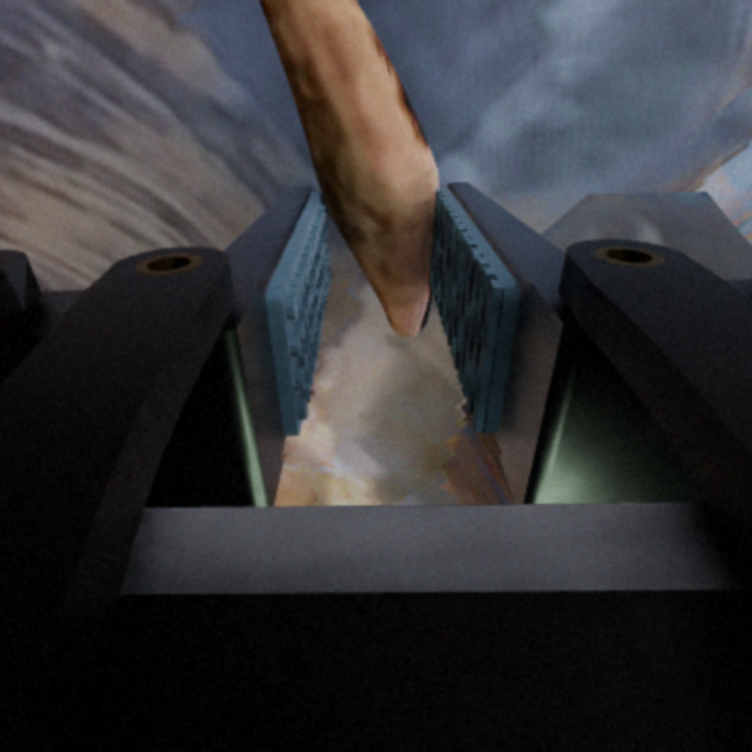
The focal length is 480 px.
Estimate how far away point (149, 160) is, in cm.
13.0
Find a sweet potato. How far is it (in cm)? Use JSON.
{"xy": [375, 108], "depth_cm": 8.8}
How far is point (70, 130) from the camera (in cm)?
12.6
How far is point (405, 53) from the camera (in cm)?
11.7
